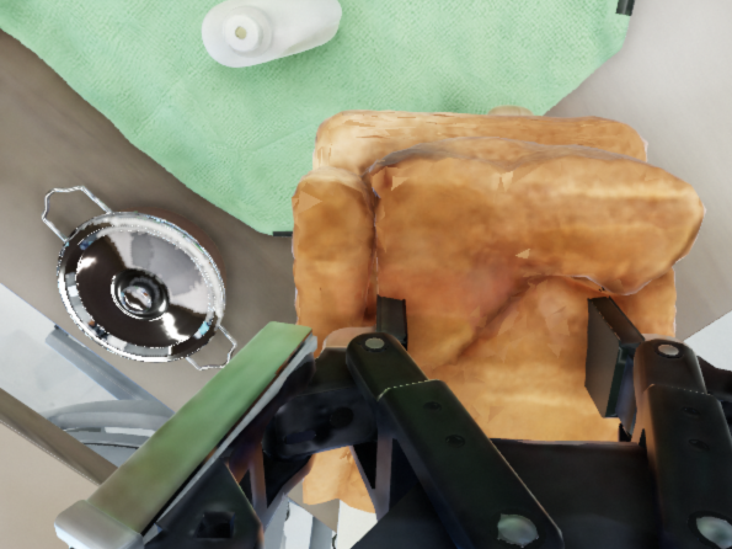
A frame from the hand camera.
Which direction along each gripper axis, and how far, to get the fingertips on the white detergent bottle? Roughly 7.8 cm left, 7.7 cm up and 9.8 cm forward.
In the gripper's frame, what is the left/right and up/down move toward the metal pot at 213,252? Aligning the claw with the metal pot at 213,252 in gripper coordinates takes 13.5 cm left and 5.2 cm down.
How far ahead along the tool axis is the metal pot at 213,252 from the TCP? 18.2 cm from the fingertips.
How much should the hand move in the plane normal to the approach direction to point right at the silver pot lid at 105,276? To line the gripper up with the silver pot lid at 105,276 in its own frame, it should move 19.6 cm left and 6.1 cm down.
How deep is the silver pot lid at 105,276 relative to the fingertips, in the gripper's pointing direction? 16.5 cm or so.
